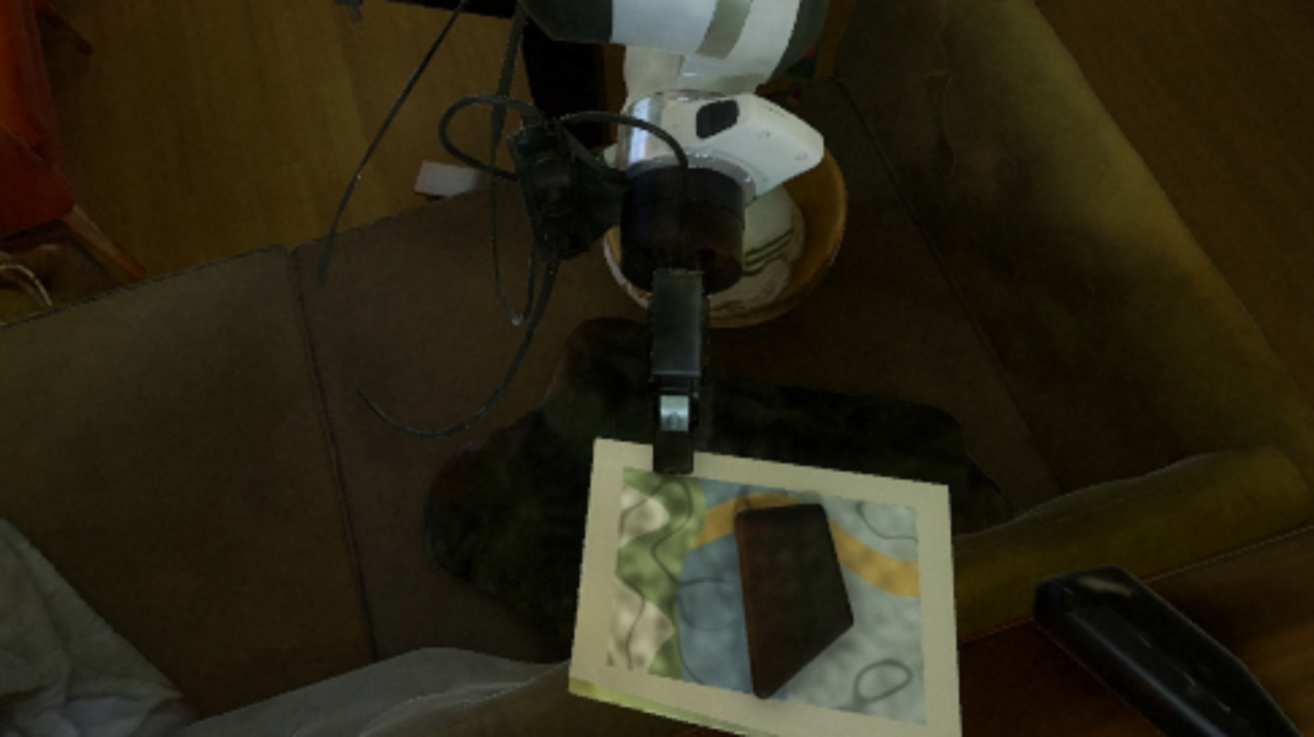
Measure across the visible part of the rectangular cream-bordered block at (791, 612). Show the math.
True size ≈ 18.6 cm
Edges: (580, 584), (956, 634)
Apparent size = √((956 - 580)² + (634 - 584)²) = 379 px
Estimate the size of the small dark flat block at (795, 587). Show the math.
True size ≈ 7.7 cm
Edges: (786, 506), (804, 669)
Apparent size = √((804 - 786)² + (669 - 506)²) = 164 px
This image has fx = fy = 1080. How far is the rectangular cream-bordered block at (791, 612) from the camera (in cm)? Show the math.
Distance = focal length · true size / apparent size = 1080 · 18.6 / 379 = 53.0 cm
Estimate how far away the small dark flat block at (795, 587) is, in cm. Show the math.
Distance = focal length · true size / apparent size = 1080 · 7.7 / 164 = 50.7 cm
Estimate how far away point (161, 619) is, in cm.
125.4
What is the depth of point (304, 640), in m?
1.233
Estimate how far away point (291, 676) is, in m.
1.218
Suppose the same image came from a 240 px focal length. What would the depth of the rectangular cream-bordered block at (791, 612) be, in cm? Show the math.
Distance = focal length · true size / apparent size = 240 · 18.6 / 379 = 11.8 cm
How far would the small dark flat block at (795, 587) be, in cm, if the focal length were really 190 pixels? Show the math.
Distance = focal length · true size / apparent size = 190 · 7.7 / 164 = 8.9 cm
